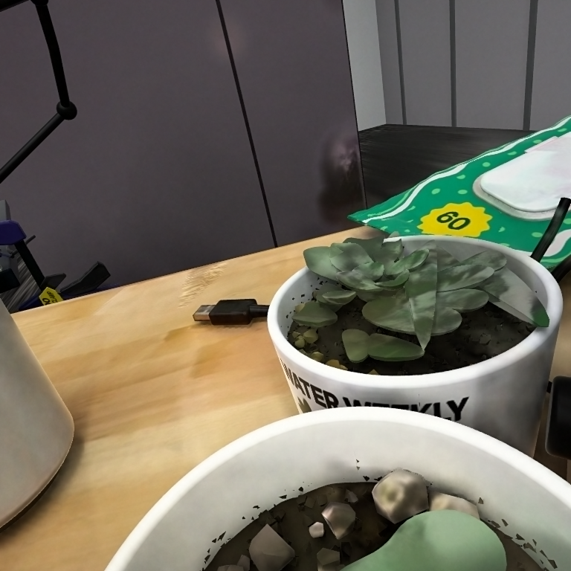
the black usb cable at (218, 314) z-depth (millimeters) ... 232
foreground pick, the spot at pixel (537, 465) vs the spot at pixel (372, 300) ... spot at pixel (537, 465)
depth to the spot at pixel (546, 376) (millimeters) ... 99
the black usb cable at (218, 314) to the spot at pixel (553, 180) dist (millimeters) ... 212
